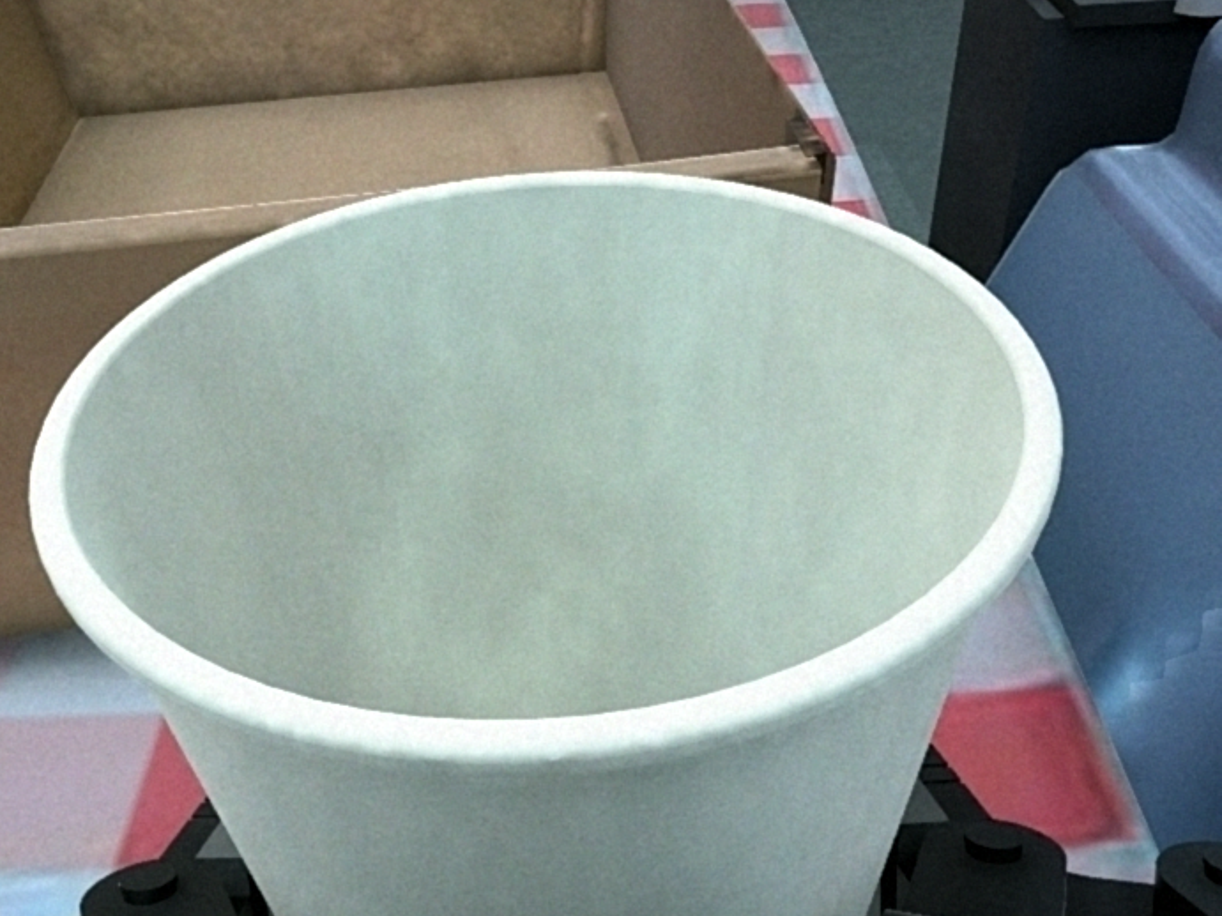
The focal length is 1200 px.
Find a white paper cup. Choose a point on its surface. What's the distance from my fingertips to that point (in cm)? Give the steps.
Where the fingertips would meet: at (575, 783), depth ≈ 15.1 cm
White paper cup: at (586, 619), depth ≈ 14.5 cm
Forward = object depth − fingertip depth = 14.5 − 15.1 = -0.6 cm
Right of the fingertips ≈ 0.1 cm
Down from the fingertips ≈ -2.1 cm
Distance = √(forward² + right² + down²) = √((-0.6)² + 0.1² + (-2.1)²) = 2.2 cm
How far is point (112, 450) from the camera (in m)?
0.094
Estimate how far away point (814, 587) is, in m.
0.124
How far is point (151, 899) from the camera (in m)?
0.105
